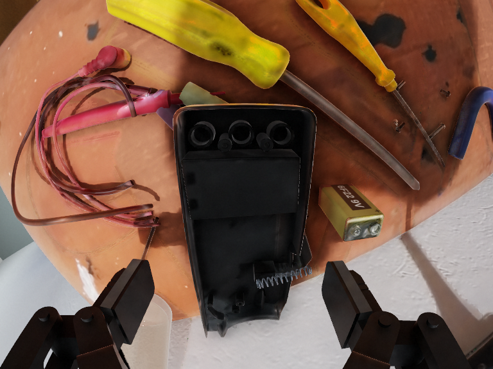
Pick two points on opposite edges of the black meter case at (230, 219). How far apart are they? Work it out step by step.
Physical size ≈ 6.9 cm
Edge pixels: (183, 222), (306, 216)
Size in the image = √((306 - 183)² + (222 - 216)²) = 123 px
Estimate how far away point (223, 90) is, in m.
0.131
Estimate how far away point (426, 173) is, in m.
0.161
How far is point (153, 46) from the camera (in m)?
0.117
